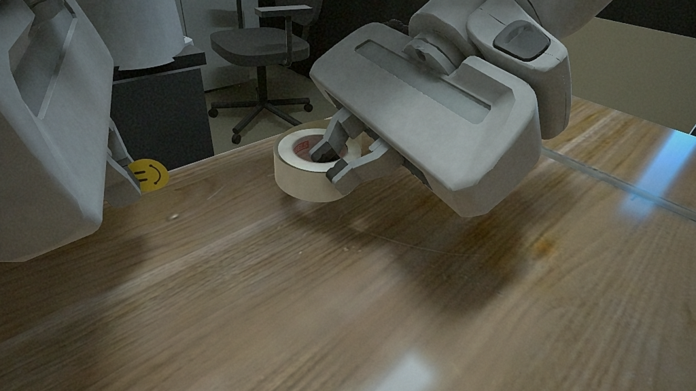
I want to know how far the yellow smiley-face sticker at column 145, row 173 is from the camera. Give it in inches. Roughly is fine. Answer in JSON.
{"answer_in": 9}
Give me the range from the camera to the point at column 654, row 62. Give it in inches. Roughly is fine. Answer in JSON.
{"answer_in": 53}
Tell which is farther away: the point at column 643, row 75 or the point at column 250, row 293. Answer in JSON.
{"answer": "point at column 643, row 75"}
